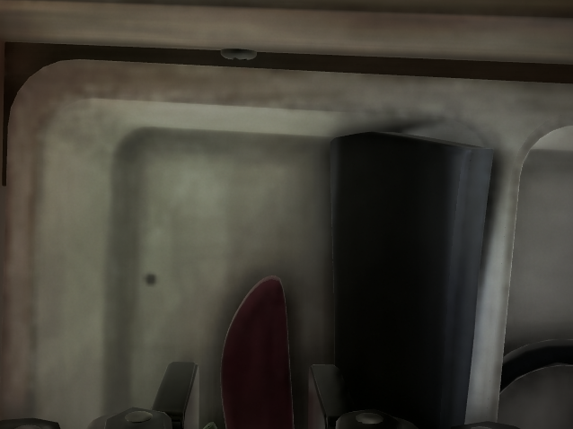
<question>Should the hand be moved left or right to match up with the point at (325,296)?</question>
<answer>Should be right.</answer>
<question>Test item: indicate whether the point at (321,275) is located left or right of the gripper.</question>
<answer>That's right.</answer>
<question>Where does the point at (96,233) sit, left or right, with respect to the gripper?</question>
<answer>left</answer>
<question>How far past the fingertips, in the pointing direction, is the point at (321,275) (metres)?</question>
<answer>The point at (321,275): 0.015 m.</answer>
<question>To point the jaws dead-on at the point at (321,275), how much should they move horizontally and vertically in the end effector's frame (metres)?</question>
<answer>The in-plane displacement from the gripper axis to the point at (321,275) amounts to 0.018 m right and 0.029 m up.</answer>
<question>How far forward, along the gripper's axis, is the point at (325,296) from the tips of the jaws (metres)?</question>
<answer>Estimated 0.015 m.</answer>
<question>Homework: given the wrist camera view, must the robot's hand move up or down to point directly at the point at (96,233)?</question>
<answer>It has to go up to point at the point at (96,233).</answer>
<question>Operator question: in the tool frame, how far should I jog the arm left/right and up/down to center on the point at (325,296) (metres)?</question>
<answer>To line the gripper up with the point at (325,296) in its own frame, it should move 0.019 m right and 0.024 m up.</answer>
